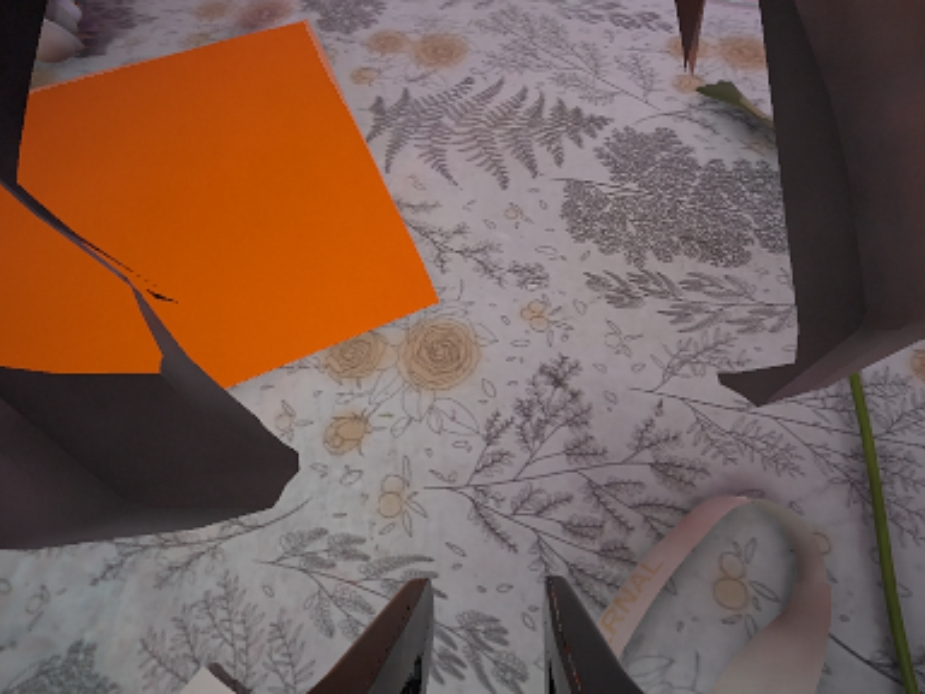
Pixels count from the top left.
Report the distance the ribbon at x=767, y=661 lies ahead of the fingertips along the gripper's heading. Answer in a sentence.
In the gripper's forward direction, the gap from the tips to the ribbon measures 4.4 centimeters.
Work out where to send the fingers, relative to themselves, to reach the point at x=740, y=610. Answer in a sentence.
Your fingertips get to the point at x=740, y=610 if you move the hand 9.2 centimeters to the right, 6.3 centimeters down and 5.9 centimeters forward.
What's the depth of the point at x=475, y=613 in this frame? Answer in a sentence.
The distance from the camera to the point at x=475, y=613 is 17.0 centimeters.
